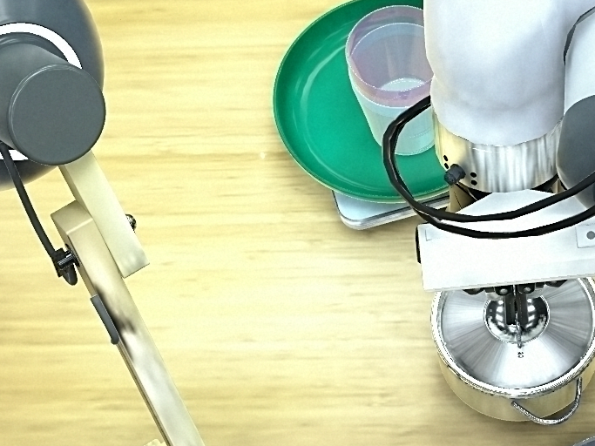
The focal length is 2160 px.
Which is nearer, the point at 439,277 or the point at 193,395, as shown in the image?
the point at 439,277

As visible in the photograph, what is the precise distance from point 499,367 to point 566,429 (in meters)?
0.08

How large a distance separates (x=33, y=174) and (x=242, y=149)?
47.3 cm

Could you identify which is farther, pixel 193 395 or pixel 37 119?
pixel 193 395

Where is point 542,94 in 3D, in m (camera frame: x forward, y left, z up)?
(1.273, -0.145, 0.076)

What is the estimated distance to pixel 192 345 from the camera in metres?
1.59

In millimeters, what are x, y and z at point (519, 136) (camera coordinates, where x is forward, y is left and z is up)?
(1290, -133, 52)

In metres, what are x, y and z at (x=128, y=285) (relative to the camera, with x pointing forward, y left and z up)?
(1.619, 0.127, -0.047)

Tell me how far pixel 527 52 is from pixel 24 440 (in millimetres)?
532

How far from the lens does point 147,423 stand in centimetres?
156.2

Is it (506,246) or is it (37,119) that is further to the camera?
(506,246)

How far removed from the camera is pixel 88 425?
61.68 inches

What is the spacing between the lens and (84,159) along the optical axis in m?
1.14

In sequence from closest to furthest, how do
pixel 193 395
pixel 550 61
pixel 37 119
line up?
pixel 37 119, pixel 550 61, pixel 193 395

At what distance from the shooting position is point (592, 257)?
129.5 centimetres

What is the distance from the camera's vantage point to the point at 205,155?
5.471ft

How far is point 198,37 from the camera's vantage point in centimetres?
172.2

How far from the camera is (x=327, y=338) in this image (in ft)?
5.18

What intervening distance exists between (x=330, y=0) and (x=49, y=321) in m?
0.35

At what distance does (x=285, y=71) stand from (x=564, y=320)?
0.31 metres

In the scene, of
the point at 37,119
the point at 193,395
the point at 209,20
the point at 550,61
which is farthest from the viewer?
the point at 209,20

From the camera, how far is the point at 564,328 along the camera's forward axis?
4.899 ft

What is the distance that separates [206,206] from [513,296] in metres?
0.29
